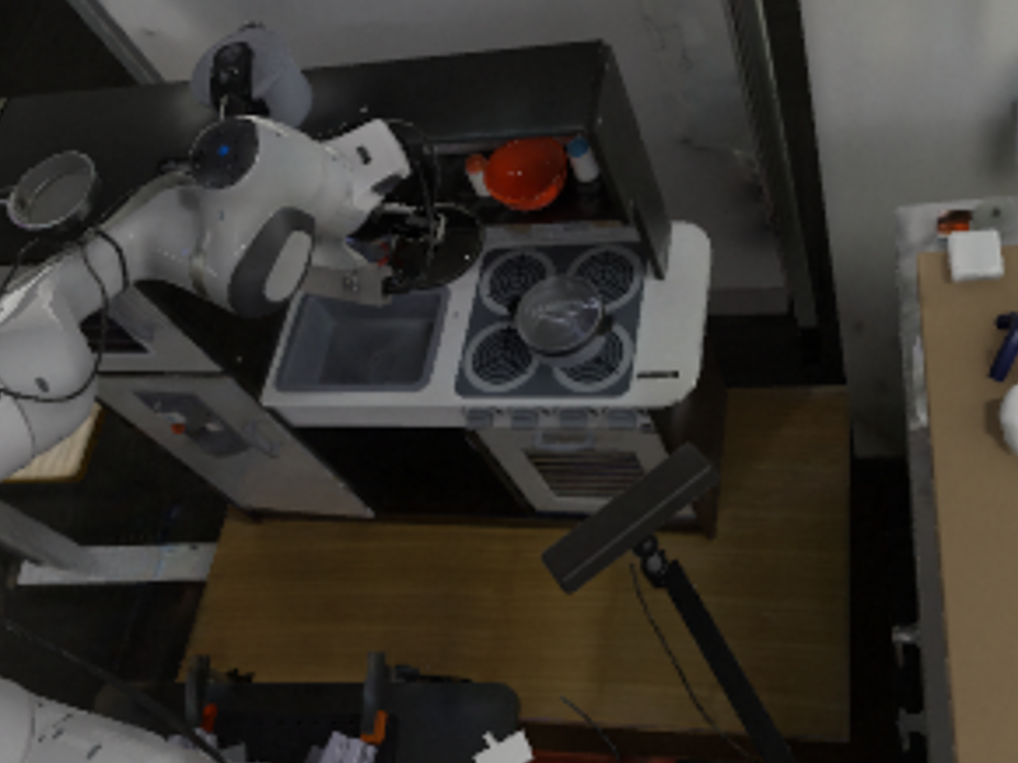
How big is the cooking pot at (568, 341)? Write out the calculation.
Real size ~ 12.4 cm
Opposite edges: (525, 343), (600, 299)
Apparent size = sqrt((600 - 525)**2 + (343 - 299)**2) = 87 px
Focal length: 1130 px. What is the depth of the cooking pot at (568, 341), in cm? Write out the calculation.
Depth = focal length * real size / apparent size = 1130 * 12.4 / 87 = 161.1 cm
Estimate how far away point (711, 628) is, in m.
1.057
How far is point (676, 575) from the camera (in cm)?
109.3
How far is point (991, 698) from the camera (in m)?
0.765
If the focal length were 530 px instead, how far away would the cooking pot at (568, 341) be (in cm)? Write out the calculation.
Depth = focal length * real size / apparent size = 530 * 12.4 / 87 = 75.5 cm
